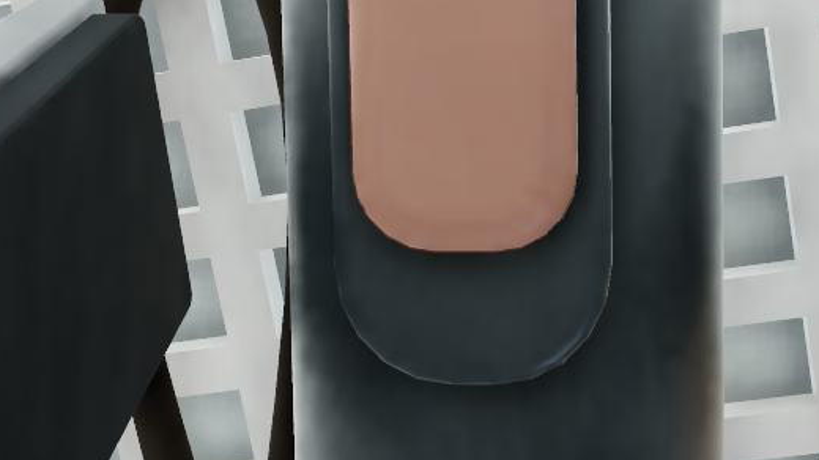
Could you estimate how far point x=257, y=320 is from the fingertips of the gripper, in meters? Tell me briefly.

Around 0.045 m to point x=257, y=320.

Could you estimate how far point x=744, y=18 is from the fingertips of the gripper, in meters? Tell me briefly.

Around 0.031 m to point x=744, y=18.

